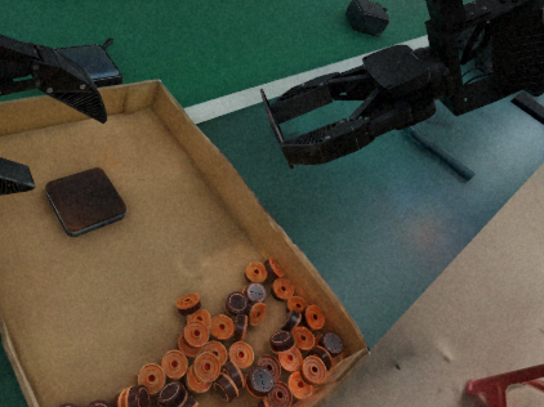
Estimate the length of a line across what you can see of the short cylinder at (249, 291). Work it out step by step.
True span ≈ 8.5 cm
Opposite edges: (232, 316), (273, 258)
Span in pixels = √((273 − 232)² + (316 − 258)²) = 71 px
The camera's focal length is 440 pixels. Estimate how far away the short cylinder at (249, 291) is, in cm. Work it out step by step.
Depth = focal length × true span / span in pixels = 440 × 8.5 / 71 = 52.7 cm
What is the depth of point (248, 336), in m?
0.485
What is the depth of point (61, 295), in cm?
45.3
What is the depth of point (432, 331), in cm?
146.6
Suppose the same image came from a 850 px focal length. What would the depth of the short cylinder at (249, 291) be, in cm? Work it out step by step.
Depth = focal length × true span / span in pixels = 850 × 8.5 / 71 = 101.8 cm
